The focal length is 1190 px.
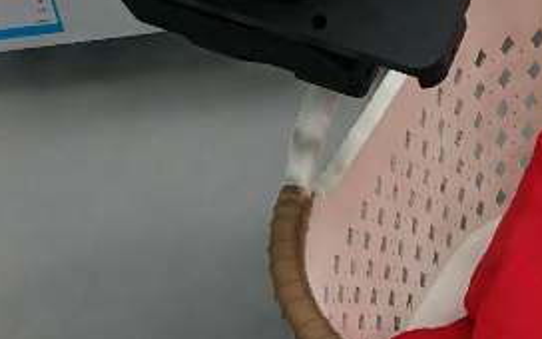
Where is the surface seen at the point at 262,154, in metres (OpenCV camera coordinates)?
(-0.005, -0.008, 0.602)

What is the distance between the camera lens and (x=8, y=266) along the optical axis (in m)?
0.571

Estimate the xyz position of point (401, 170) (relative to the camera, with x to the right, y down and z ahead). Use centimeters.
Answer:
(4.8, 0.0, 44.0)

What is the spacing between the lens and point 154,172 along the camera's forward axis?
0.600 metres

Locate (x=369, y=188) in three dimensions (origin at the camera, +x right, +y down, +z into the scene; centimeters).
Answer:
(3.4, 0.7, 41.4)

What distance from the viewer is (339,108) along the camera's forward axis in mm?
617

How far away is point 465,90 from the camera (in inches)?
18.33

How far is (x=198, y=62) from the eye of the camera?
0.646 metres

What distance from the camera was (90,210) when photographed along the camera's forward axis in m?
0.588

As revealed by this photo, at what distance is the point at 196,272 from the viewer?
0.560m

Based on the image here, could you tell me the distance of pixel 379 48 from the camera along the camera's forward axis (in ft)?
0.921

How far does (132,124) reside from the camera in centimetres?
62.2

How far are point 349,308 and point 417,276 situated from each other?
0.070 meters
